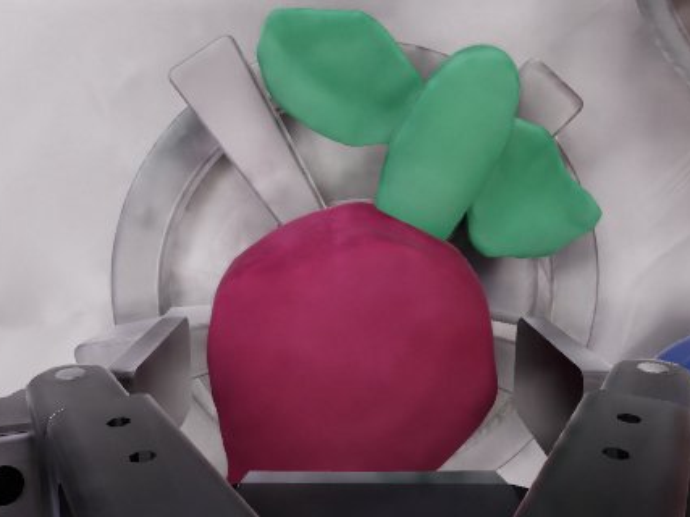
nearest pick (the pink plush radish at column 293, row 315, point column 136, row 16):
pink plush radish at column 293, row 315
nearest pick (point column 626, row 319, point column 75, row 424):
point column 75, row 424
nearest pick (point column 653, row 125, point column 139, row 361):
point column 139, row 361
